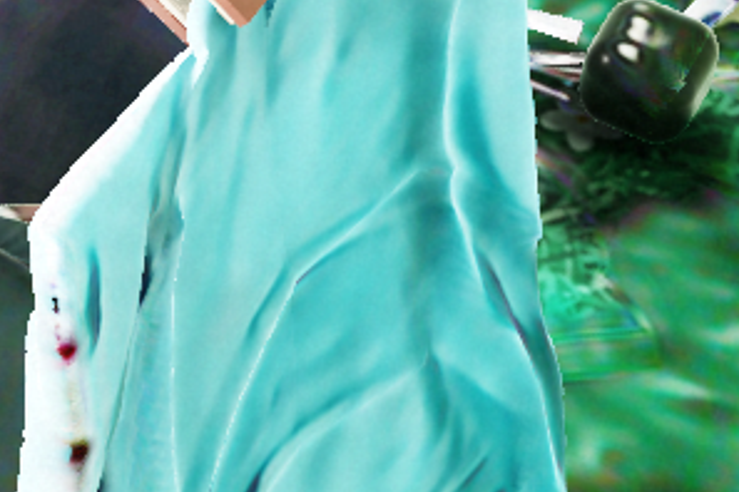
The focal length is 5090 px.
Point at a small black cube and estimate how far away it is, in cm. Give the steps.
Pixel: (660, 68)
Opposite edges: (622, 131), (672, 10)
Size in pixels = sqrt((672 - 622)**2 + (131 - 10)**2) = 131 px
True size ~ 4.5 cm
Distance = focal length * true size / size in pixels = 5090 * 4.5 / 131 = 174.8 cm
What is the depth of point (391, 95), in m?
1.226
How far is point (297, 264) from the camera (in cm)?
121.0
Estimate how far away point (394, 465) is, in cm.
127.0
